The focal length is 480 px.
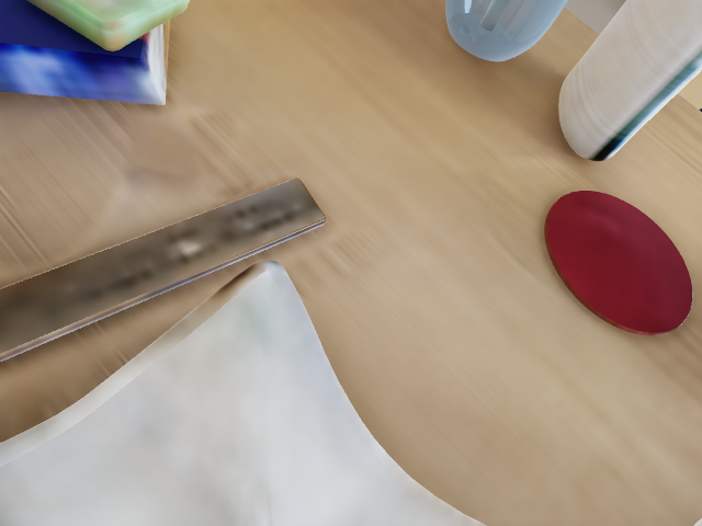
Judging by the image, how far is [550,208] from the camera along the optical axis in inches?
10.06

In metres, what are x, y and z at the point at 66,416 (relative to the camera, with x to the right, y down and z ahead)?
(-0.062, 0.033, 0.105)

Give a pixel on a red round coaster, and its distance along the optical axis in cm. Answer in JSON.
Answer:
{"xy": [654, 288], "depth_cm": 24.4}

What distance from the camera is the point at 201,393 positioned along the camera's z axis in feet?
0.35

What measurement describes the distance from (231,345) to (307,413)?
0.02 meters

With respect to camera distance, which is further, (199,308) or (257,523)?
(199,308)

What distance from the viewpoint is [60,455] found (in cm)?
9.9

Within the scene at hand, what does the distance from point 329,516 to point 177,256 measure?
0.12 m

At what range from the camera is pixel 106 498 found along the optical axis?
0.306 feet

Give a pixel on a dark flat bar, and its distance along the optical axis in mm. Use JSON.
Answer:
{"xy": [22, 330], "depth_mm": 158}

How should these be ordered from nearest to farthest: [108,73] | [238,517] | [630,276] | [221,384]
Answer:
[238,517] < [221,384] < [108,73] < [630,276]

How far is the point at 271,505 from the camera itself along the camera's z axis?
0.295 ft

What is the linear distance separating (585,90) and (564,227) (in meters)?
0.09

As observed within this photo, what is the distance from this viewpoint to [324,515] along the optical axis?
0.10 m

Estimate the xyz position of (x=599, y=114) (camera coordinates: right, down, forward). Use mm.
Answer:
(135, -81, 262)

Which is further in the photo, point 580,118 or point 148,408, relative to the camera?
point 580,118

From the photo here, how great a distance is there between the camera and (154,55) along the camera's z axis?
216 mm

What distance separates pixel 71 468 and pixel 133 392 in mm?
18

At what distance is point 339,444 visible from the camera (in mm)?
117
